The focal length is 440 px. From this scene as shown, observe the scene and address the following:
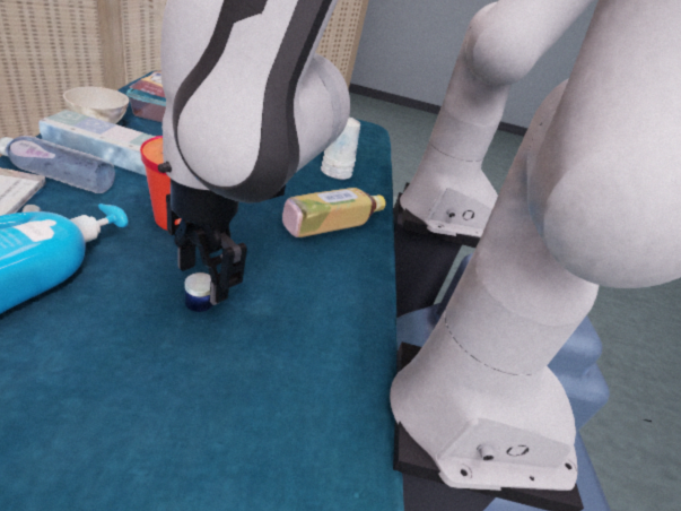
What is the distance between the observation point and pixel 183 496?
0.399 metres

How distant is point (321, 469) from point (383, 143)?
942 mm

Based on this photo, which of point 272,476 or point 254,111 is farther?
point 272,476

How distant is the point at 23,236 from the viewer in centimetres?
51.5

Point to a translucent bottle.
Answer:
(96,181)

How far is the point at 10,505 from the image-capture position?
0.364m

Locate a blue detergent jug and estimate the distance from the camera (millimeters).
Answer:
[28,248], 506 millimeters

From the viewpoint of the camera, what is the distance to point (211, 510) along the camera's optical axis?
0.396m

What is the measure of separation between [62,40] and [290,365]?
4.166 feet

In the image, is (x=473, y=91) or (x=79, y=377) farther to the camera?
(x=473, y=91)

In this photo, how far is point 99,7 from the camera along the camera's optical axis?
1260 millimetres

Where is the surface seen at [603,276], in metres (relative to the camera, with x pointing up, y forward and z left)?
(-0.012, 0.257, -0.155)

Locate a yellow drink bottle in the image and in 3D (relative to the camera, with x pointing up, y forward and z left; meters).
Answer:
(357,211), at (0.080, 0.801, -0.031)

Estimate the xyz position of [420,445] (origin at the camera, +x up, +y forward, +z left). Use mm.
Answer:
(-207, 473, -87)

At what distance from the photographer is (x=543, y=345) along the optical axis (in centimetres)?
37.8

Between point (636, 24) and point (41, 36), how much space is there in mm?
1473

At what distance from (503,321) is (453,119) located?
507mm

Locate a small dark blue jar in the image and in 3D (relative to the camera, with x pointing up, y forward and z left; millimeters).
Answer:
(200,305), at (-66, 571, 185)

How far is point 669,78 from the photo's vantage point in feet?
0.760

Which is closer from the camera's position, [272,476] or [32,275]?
[272,476]

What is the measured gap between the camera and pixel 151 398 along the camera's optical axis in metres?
0.468
